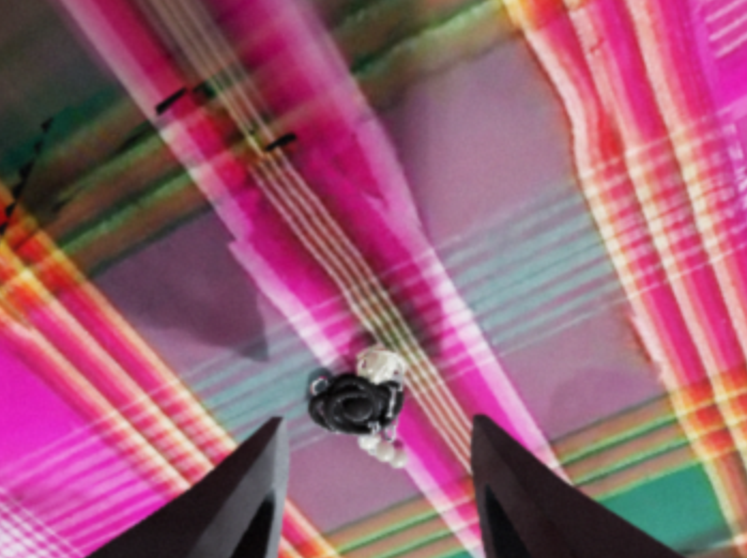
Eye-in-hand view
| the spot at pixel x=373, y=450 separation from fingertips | 3 cm |
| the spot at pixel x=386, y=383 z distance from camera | 12 cm |
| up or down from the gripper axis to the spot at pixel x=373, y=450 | down |
